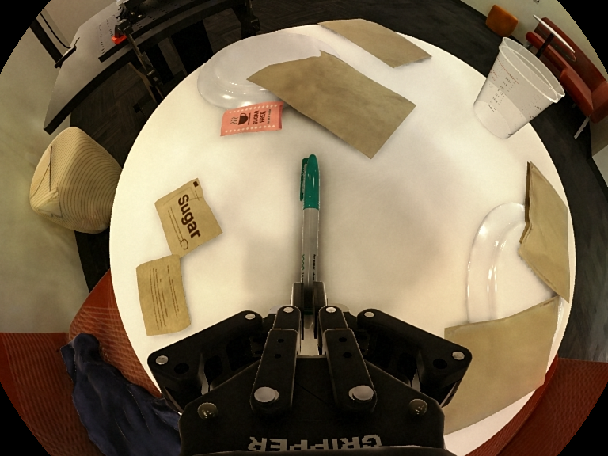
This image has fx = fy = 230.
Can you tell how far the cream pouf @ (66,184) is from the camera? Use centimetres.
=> 58.7
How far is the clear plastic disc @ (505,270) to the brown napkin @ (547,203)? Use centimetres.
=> 14.9
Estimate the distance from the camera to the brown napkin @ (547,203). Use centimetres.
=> 18.2
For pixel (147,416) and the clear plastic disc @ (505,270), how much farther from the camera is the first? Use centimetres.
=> 15.9
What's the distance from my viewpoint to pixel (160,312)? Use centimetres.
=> 15.9
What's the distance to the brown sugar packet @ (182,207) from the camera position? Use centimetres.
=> 18.5
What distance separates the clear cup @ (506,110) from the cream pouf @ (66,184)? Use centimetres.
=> 125.4
